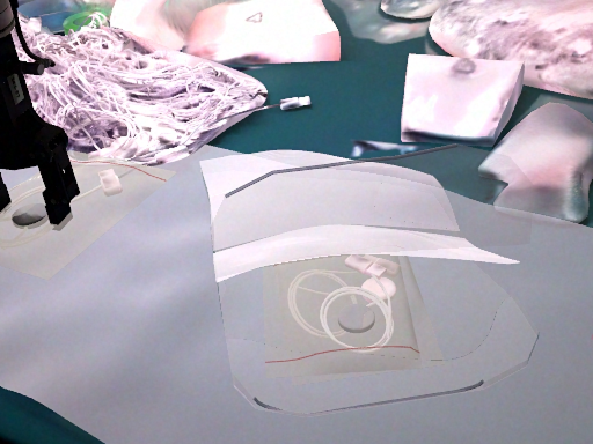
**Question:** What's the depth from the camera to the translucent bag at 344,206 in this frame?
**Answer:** 25.8 in

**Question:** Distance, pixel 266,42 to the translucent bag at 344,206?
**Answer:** 19.6 in

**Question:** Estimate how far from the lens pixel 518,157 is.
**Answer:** 34.8 in

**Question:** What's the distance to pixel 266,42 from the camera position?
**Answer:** 43.3 in

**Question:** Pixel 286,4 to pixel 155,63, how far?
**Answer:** 8.0 in

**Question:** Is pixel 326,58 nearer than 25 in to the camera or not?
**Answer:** nope

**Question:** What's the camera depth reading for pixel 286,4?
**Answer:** 45.7 in

